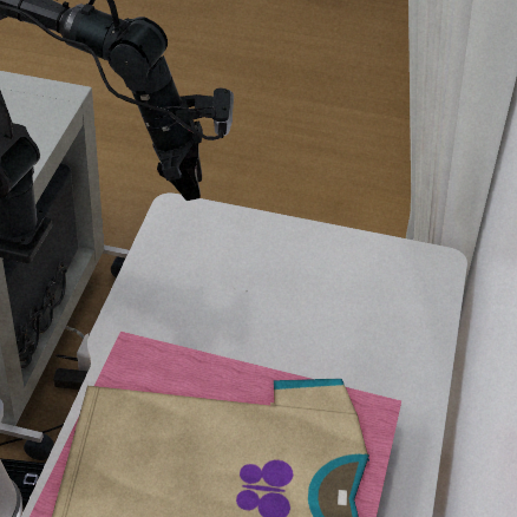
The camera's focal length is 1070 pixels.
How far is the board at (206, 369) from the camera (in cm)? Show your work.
True size ~ 29.7 cm
Endpoints: (107, 358), (297, 380)
Apparent size = sqrt((297 - 107)**2 + (380 - 358)**2) = 191 px
Distance from the camera = focal length * true size / apparent size = 1070 * 29.7 / 191 = 166.4 cm
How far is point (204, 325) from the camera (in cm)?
180.5
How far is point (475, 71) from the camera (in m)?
1.78
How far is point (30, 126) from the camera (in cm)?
237.9
